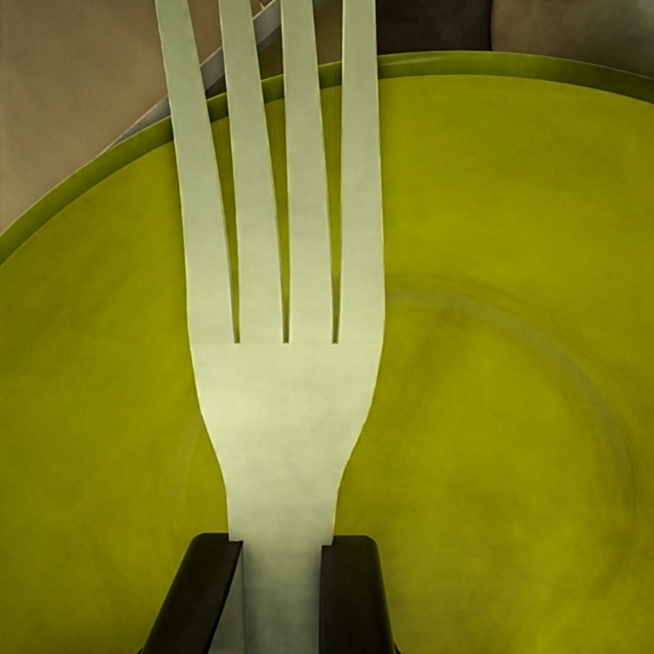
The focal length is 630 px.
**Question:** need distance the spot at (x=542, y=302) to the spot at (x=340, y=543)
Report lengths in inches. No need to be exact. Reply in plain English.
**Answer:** Just about 3in.

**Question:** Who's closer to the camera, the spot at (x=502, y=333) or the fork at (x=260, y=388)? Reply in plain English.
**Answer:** That would be the fork at (x=260, y=388).

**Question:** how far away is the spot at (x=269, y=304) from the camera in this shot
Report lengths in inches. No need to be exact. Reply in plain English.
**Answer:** The spot at (x=269, y=304) sits about 3in away.

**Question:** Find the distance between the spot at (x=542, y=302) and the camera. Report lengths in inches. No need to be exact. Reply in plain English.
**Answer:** I'd estimate 5in.

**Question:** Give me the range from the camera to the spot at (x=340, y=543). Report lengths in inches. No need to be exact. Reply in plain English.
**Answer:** I'd estimate 3in.

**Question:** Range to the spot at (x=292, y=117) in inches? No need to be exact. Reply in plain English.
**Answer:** Close to 3in.

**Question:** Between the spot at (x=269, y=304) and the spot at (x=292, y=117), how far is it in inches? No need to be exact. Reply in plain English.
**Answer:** Roughly 1in in a straight line.

